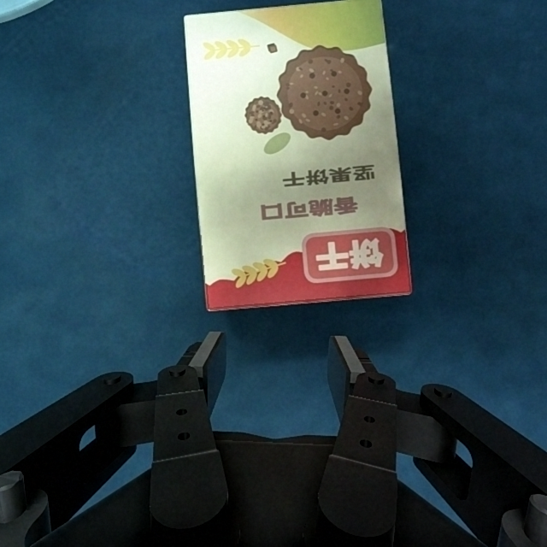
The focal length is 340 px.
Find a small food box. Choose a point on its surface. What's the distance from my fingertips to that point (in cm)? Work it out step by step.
Where the fingertips would meet: pixel (276, 358), depth ≈ 15.0 cm
Small food box: pixel (310, 219), depth ≈ 16.5 cm
Forward = object depth - fingertip depth = 16.5 - 15.0 = 1.5 cm
Right of the fingertips ≈ 1.7 cm
Down from the fingertips ≈ -6.4 cm
Straight-line distance = sqrt(forward^2 + right^2 + down^2) = sqrt(1.5^2 + 1.7^2 + (-6.4)^2) = 6.8 cm
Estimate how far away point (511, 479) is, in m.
0.073
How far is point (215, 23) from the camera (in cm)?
17.1
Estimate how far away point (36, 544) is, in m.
0.055
